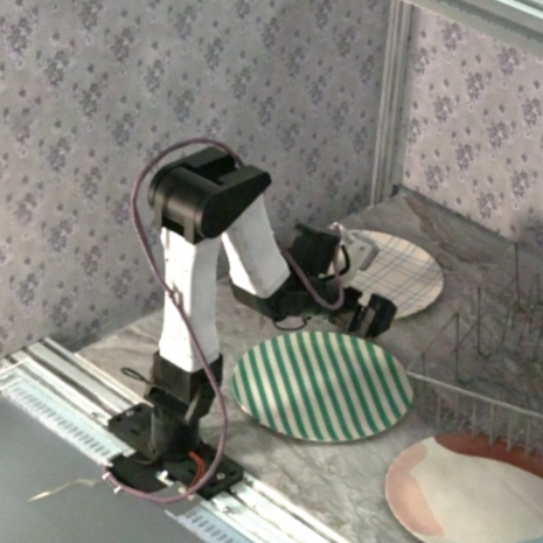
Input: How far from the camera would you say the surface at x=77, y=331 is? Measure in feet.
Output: 8.1 feet
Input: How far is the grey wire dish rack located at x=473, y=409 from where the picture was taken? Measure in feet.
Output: 7.2 feet
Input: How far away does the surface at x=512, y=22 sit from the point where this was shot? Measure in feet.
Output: 3.9 feet
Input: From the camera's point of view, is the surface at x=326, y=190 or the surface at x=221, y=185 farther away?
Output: The surface at x=326, y=190
